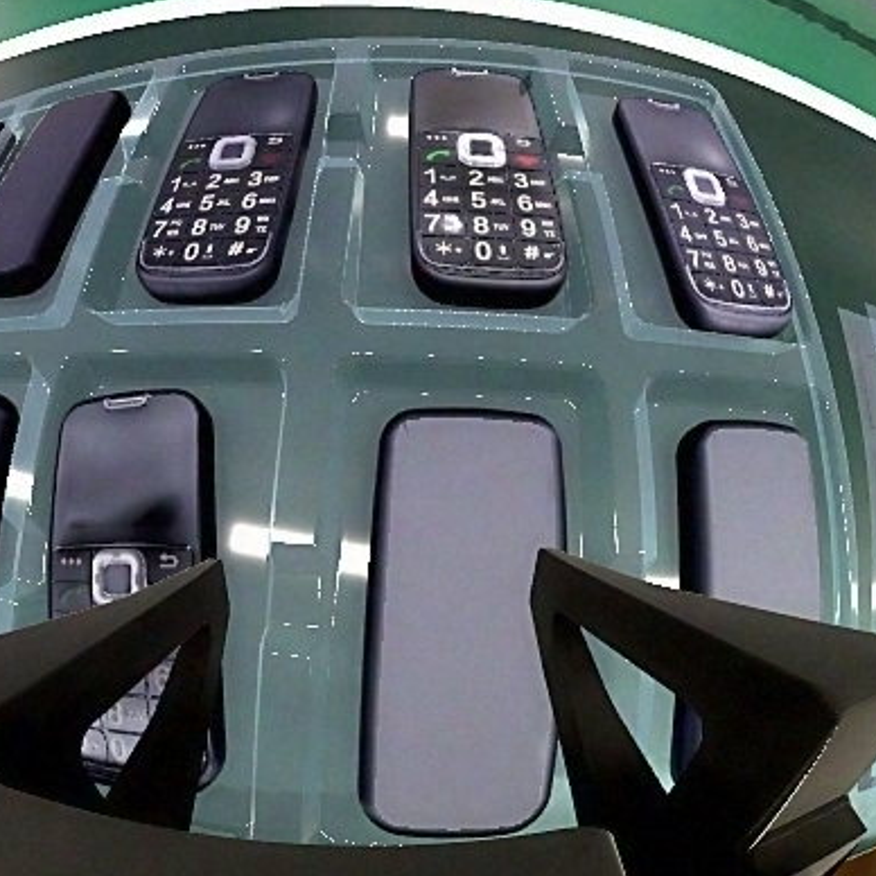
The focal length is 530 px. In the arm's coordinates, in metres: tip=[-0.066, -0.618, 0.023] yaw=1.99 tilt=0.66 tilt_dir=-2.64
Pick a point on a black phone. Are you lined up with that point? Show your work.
Black phone: at (441, 624)
Spot straight below the gripper: (382, 585)
Offset right in the image ≈ 0.014 m
Offset up in the image ≈ -0.011 m
Image right, in the arm's axes = (cos(yaw), sin(yaw)) = (cos(1.99), sin(1.99)) = (-0.407, 0.913)
Image up, in the arm's axes = (-sin(yaw), cos(yaw)) = (-0.913, -0.407)
Move = offset right × image right + offset up × image up = 0.014 × (-0.407, 0.913) + (-0.011) × (-0.913, -0.407) = (0.004, 0.017) m
New position = tip + move = (-0.066, -0.618) + (0.004, 0.017) = (-0.062, -0.601) m
Distance to move = √(0.004² + 0.017²) = 0.017 m
Lined up (within 0.02 m)? 0.017 < 0.02, so yes
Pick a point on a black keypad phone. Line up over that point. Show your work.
Black keypad phone: at (509, 204)
Spot straight below the gripper: (382, 585)
Offset right in the image ≈ 0.043 m
Offset up in the image ≈ 0.120 m
Image right, in the arm's axes = (cos(yaw), sin(yaw)) = (cos(1.99), sin(1.99)) = (-0.407, 0.913)
Image up, in the arm's axes = (-sin(yaw), cos(yaw)) = (-0.913, -0.407)
Move = offset right × image right + offset up × image up = 0.043 × (-0.407, 0.913) + 0.120 × (-0.913, -0.407) = (-0.127, -0.010) m
New position = tip + move = (-0.066, -0.618) + (-0.127, -0.010) = (-0.193, -0.628) m
Distance to move = √((-0.127)² + (-0.010)²) = 0.127 m
Lined up to begin with (within 0.02 m)? 0.127 ≥ 0.02, so no
